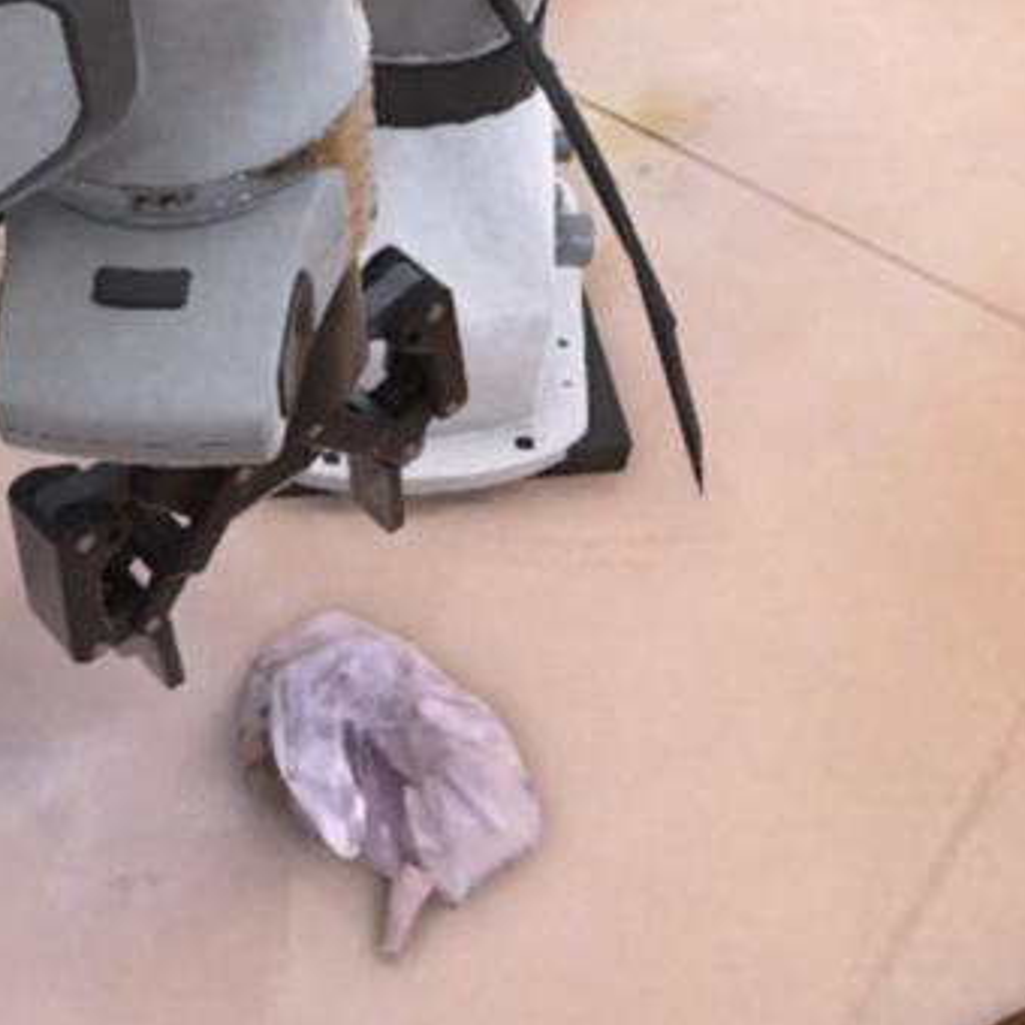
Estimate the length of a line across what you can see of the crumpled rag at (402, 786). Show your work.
Physical span ≈ 11.6 cm
Endpoints: (281, 636), (482, 885)
Span in the image = sqrt((482 - 281)^2 + (885 - 636)^2) = 320 px
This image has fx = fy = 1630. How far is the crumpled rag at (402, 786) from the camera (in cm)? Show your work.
Distance = focal length * physical span / span in the image = 1630 * 11.6 / 320 = 59.1 cm
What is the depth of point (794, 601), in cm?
64.8
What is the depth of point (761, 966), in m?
0.557
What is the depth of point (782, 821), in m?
0.590
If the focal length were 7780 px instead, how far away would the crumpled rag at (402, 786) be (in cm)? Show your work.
Distance = focal length * physical span / span in the image = 7780 * 11.6 / 320 = 282.0 cm
